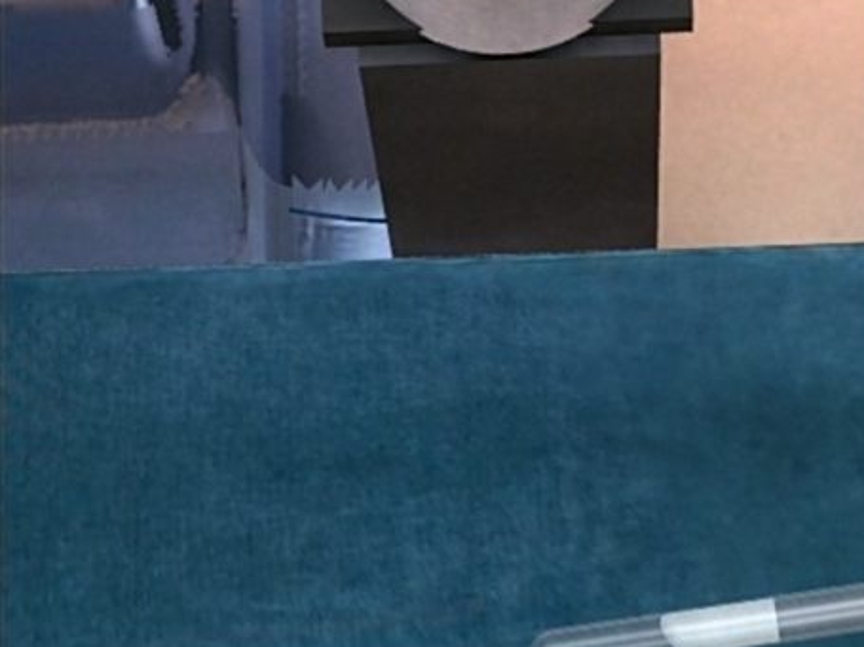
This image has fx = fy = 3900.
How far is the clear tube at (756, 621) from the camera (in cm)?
162.5
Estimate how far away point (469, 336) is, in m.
1.75
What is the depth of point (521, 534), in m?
1.72
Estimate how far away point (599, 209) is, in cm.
199.3
